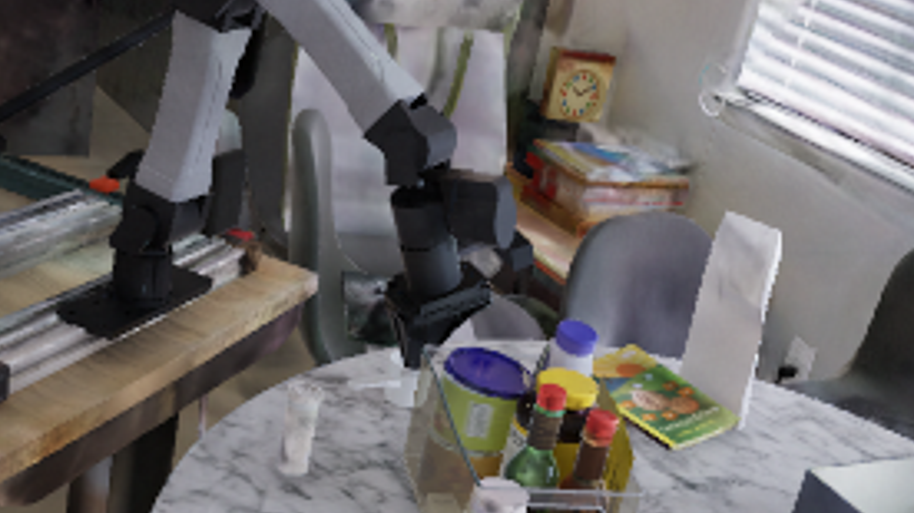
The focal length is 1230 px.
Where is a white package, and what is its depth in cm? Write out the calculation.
Position in the image: (753, 276)
Endpoints: (712, 398), (749, 219)
Apparent size = √((749 - 712)² + (398 - 219)²) = 183 px
True size ≈ 22.6 cm
Distance from the camera = focal length · true size / apparent size = 1230 · 22.6 / 183 = 151.9 cm
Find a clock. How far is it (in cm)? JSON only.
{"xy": [564, 104], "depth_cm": 318.7}
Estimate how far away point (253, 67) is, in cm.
247.9
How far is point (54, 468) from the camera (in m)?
1.225
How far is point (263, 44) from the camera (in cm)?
249.1
